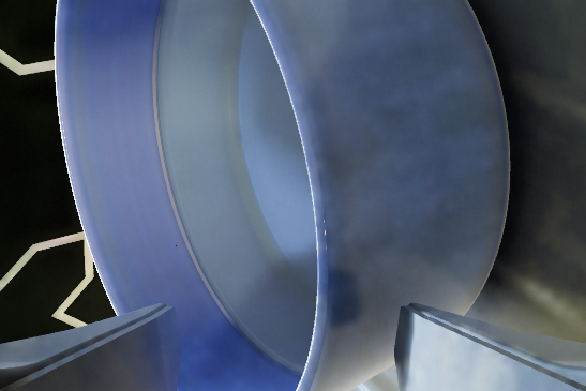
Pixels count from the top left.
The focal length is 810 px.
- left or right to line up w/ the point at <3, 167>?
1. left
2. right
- 1
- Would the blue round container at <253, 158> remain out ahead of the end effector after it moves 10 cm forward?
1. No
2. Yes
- 1
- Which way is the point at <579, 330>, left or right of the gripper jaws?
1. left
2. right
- 2
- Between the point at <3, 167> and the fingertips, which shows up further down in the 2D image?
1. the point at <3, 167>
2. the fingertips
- 2
